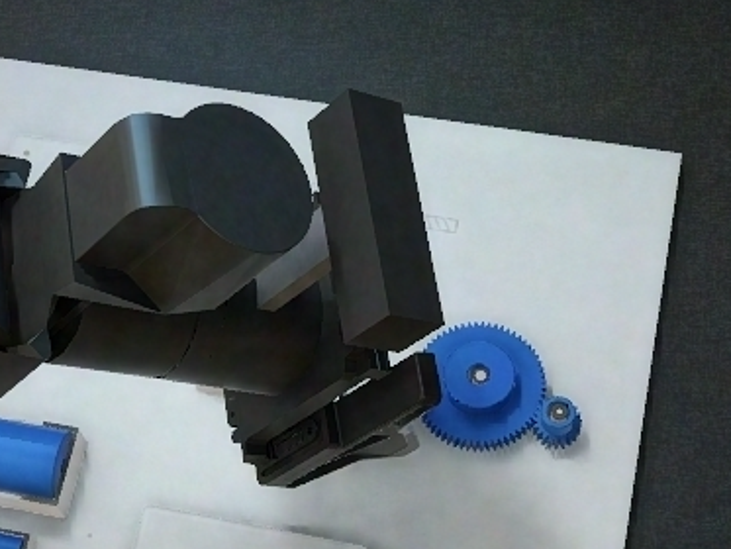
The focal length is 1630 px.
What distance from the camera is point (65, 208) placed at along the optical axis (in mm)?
546

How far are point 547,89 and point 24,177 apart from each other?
0.35 metres

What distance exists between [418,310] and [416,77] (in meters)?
0.32

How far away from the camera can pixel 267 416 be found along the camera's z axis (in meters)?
0.65

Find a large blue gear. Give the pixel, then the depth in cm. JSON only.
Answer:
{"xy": [473, 424], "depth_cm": 75.9}

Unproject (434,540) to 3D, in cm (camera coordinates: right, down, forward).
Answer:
(3.1, 12.1, 74.7)

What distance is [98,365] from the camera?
59.1 cm

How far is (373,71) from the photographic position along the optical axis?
864mm

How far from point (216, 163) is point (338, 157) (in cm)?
6.3

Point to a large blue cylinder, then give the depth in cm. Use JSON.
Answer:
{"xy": [6, 449], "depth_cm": 73.9}

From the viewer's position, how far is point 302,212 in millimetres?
552

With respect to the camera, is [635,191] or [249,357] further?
[635,191]

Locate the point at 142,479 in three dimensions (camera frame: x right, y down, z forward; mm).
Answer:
(-106, 97, 766)

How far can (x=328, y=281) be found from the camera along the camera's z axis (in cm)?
63.2

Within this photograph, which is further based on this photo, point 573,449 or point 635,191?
point 635,191

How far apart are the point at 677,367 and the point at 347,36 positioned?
24.9 centimetres

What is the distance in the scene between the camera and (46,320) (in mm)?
556

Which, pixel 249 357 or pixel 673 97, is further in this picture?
pixel 673 97

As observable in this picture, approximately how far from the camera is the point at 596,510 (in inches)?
29.49
